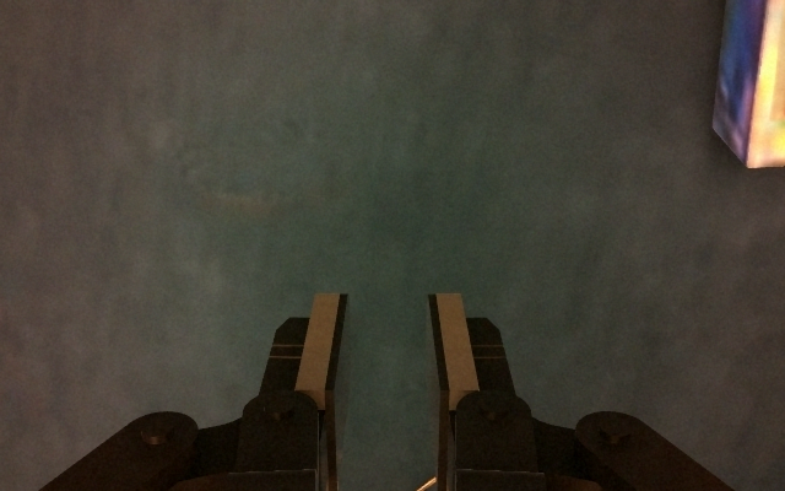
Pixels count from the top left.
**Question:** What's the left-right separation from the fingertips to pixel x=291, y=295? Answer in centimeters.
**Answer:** About 3 centimeters to the left, I think.

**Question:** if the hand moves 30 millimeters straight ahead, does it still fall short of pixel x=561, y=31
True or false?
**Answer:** True

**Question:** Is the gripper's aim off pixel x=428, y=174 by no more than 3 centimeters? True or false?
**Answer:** True

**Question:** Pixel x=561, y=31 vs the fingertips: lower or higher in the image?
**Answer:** In the image, pixel x=561, y=31 appears higher than the fingertips.

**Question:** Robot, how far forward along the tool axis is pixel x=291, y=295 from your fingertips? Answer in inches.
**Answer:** About 3 inches.

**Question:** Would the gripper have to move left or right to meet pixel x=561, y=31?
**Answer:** Right, that's it.

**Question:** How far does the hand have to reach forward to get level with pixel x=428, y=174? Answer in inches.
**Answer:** Looks like 3 inches.

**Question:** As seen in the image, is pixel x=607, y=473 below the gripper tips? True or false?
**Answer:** True.

